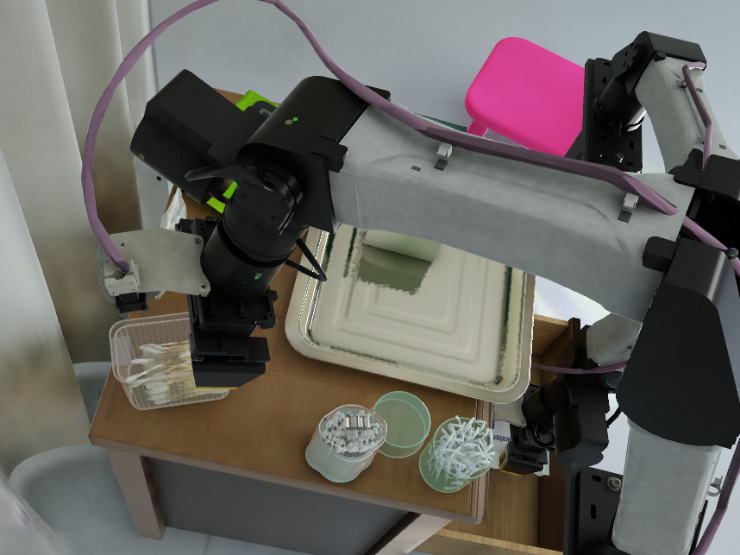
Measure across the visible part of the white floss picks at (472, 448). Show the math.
Real size ≈ 5.3 cm
Edges: (440, 437), (492, 455)
Size in pixels = √((492 - 440)² + (455 - 437)²) = 55 px
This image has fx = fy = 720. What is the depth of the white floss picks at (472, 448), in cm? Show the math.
Distance from the camera = focal length × real size / size in pixels = 720 × 5.3 / 55 = 69.4 cm
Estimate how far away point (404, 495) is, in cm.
70.6
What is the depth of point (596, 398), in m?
0.908
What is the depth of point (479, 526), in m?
1.107
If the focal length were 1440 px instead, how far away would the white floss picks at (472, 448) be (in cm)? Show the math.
Distance from the camera = focal length × real size / size in pixels = 1440 × 5.3 / 55 = 138.8 cm
